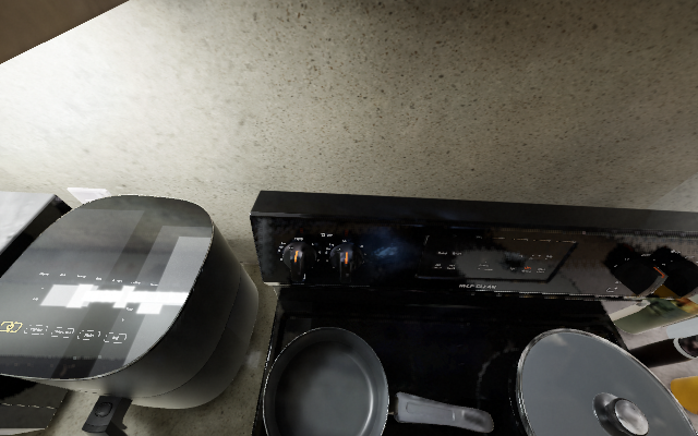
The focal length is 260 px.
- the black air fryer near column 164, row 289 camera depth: 34.8 centimetres
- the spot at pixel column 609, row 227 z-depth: 39.5 centimetres
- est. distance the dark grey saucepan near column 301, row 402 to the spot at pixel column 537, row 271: 46.7 centimetres
